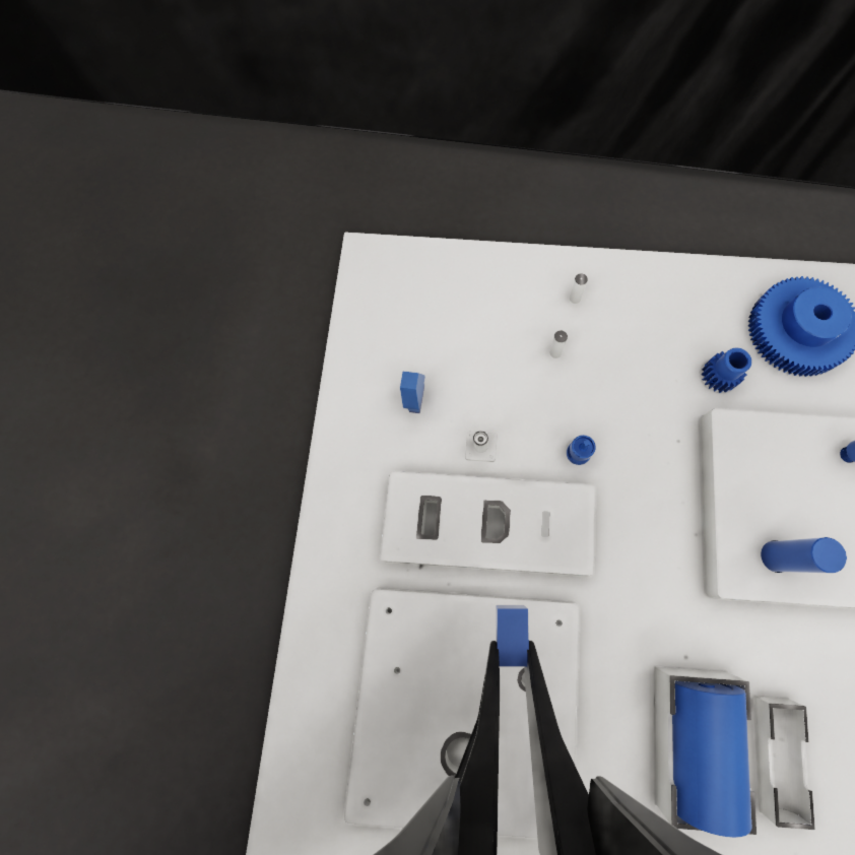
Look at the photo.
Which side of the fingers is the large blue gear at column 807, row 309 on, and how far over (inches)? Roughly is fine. right by 7 in
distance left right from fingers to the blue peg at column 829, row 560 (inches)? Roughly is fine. right by 6 in
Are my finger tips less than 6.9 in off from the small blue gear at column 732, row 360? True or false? false
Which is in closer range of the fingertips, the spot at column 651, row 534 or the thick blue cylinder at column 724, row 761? the thick blue cylinder at column 724, row 761
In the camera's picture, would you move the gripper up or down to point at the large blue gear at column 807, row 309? up
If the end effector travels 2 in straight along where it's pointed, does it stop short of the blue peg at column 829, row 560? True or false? true
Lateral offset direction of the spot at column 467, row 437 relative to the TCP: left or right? left
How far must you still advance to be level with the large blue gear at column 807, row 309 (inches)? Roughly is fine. 8 in
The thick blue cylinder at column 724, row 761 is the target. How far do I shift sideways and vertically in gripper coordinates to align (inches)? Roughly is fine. right by 4 in, down by 3 in
